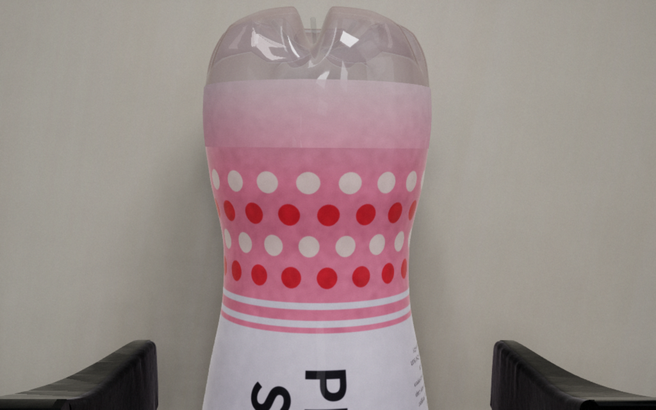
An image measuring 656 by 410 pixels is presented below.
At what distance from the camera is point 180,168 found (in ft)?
0.891

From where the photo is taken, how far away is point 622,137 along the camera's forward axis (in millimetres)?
261

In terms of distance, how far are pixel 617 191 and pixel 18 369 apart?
0.765ft

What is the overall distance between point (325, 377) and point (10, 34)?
17.3cm

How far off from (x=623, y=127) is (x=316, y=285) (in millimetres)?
131

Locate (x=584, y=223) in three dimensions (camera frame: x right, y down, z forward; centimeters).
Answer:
(9.2, 0.7, 26.5)

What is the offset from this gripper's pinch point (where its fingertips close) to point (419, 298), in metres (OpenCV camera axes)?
(0.034, -0.017, 0.053)

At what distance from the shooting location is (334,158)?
19.9 centimetres

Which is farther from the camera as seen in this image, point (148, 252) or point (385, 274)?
point (148, 252)

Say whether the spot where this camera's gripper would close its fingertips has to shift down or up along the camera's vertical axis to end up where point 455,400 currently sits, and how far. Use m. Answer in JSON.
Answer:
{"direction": "down", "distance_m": 0.022}

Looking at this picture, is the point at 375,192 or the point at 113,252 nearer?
the point at 375,192

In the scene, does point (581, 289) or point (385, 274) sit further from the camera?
point (581, 289)

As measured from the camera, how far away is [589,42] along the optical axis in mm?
259

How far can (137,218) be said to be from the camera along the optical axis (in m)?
0.275

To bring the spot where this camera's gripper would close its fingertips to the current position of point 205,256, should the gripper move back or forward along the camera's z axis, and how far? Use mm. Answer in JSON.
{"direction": "forward", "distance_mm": 56}

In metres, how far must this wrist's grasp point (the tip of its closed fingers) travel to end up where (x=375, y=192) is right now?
0.058

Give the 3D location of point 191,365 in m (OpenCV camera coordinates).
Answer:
(-0.052, 0.061, 0.279)

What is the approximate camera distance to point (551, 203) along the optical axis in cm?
26.5

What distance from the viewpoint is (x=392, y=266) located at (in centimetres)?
21.7

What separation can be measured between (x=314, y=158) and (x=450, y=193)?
8.4cm

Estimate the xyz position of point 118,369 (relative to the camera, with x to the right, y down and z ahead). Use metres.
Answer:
(-0.053, 0.042, 0.187)

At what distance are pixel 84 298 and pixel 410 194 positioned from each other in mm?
137

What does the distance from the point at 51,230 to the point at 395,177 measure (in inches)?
5.58

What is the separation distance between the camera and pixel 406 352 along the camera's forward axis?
0.221 m

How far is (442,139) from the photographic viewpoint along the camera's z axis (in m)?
0.265
